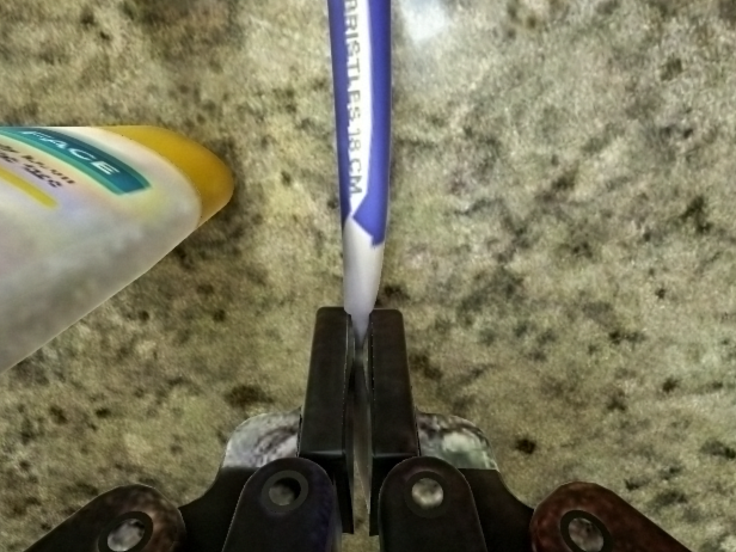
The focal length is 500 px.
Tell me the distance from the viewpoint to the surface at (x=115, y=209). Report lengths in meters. 0.079 m
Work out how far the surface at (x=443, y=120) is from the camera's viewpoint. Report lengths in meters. 0.133 m
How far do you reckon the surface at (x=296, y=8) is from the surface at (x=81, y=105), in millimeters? 65 mm
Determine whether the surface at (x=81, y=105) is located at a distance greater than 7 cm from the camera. Yes
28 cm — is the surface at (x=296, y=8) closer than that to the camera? Yes
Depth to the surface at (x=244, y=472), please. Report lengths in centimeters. 7.2 cm
